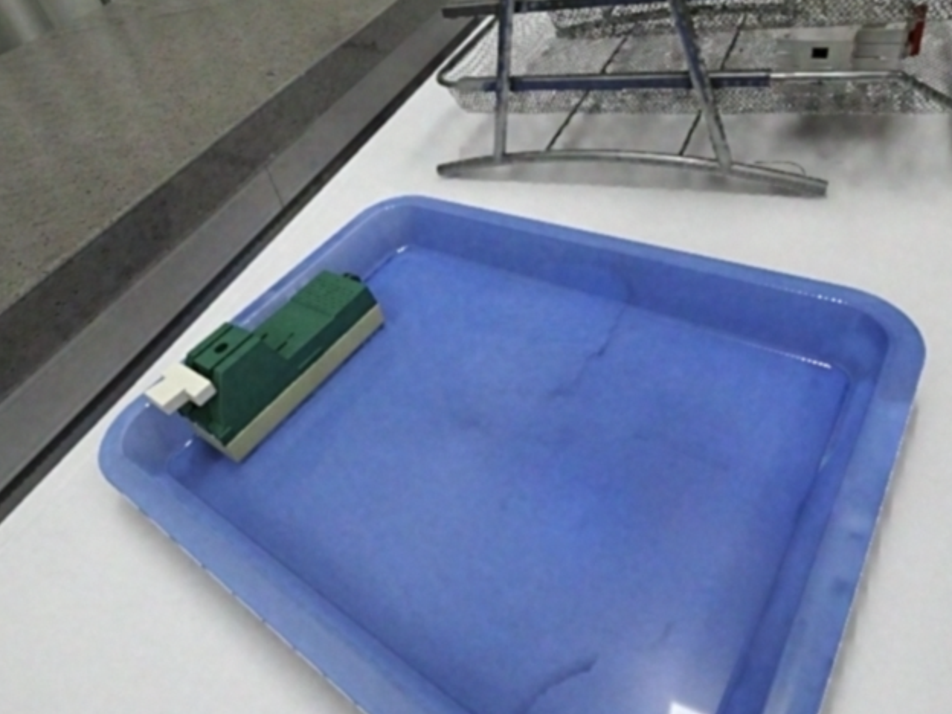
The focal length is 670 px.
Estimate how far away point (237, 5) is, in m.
0.783
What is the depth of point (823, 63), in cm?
40.6
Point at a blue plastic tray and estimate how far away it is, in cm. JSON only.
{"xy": [627, 652], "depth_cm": 23.2}
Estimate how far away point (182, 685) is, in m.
0.263
